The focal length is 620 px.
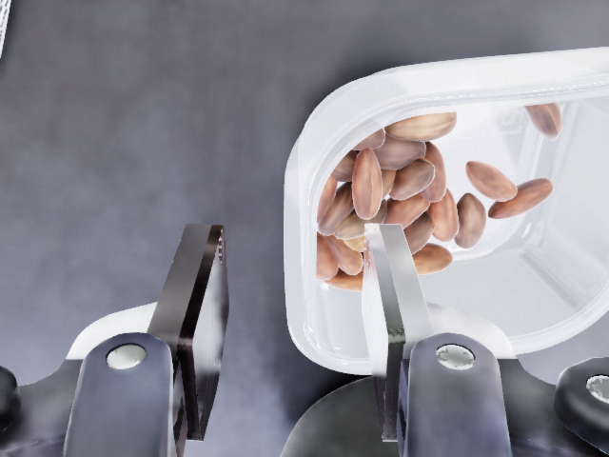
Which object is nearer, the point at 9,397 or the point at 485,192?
the point at 9,397

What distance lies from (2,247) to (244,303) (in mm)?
69

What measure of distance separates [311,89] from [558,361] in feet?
0.495

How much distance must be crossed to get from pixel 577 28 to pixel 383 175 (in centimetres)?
5.7

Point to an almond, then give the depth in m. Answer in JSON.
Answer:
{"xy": [543, 188], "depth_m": 0.165}

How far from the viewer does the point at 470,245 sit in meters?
0.176

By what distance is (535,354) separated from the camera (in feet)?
0.743

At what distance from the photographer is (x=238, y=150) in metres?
0.155

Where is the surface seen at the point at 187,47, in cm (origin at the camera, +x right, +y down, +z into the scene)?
(-2.6, -4.0, 13.6)

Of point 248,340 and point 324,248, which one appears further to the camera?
point 248,340

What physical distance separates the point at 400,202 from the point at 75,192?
8.4 centimetres

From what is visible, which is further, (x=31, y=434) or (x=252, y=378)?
(x=252, y=378)

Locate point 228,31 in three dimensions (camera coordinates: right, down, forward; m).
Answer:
(-0.017, -0.043, 0.136)

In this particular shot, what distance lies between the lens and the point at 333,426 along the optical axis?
0.194m

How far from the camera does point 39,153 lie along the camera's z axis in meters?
0.147

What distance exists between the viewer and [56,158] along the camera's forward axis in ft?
0.488

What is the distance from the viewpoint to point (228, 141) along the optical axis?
153mm

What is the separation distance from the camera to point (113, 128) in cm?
14.6
